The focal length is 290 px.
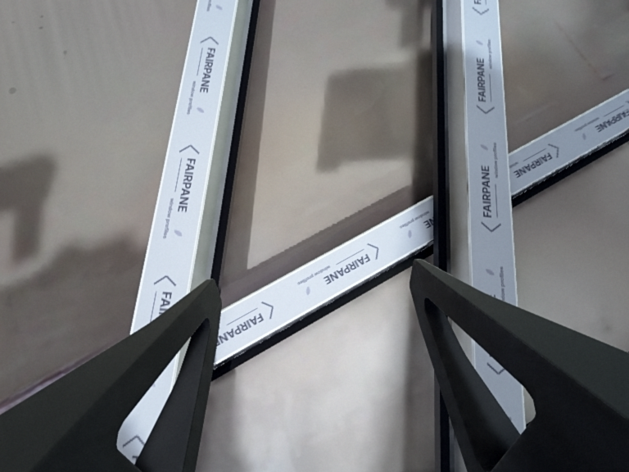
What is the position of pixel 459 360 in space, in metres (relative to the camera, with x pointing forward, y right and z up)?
(0.092, 0.046, -0.040)

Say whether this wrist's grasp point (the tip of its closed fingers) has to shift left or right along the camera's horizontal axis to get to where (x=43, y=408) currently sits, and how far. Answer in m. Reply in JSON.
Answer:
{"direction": "left", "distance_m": 0.048}

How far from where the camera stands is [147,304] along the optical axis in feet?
0.625

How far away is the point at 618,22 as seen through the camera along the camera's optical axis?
329 millimetres

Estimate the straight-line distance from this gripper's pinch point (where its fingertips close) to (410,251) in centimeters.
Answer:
14.8

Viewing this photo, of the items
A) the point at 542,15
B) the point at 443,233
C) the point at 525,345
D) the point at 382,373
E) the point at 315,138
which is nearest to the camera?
the point at 525,345

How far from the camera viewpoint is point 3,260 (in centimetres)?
24.8

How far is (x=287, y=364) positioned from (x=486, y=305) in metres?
0.211

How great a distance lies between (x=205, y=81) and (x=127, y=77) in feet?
0.380

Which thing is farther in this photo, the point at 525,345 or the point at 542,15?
the point at 542,15

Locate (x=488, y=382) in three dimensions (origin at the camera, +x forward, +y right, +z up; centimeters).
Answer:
(18.9, 11.4, -9.5)

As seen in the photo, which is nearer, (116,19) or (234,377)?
(234,377)

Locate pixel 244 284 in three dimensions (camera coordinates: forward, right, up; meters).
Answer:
(0.257, -0.062, -0.043)

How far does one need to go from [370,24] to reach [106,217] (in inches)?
12.86

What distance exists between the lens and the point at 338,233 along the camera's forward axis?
0.270 metres

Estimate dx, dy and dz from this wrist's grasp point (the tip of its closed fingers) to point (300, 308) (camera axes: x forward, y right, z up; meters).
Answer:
(0.111, -0.010, -0.038)

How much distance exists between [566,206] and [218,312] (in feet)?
1.129

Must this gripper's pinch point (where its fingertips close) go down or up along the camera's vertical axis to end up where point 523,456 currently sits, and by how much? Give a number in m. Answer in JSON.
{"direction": "down", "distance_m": 0.027}

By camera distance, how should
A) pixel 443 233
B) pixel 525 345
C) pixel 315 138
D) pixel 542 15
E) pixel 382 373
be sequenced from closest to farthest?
pixel 525 345
pixel 443 233
pixel 382 373
pixel 315 138
pixel 542 15

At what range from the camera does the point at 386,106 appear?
29.4 cm

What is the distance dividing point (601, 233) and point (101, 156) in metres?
0.487

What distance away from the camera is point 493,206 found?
0.214 metres

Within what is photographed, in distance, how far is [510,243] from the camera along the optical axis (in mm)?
209

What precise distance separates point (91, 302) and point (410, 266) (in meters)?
0.278

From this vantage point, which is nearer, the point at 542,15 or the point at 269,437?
the point at 269,437

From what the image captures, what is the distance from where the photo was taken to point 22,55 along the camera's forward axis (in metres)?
0.278

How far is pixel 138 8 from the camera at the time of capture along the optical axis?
0.963 ft
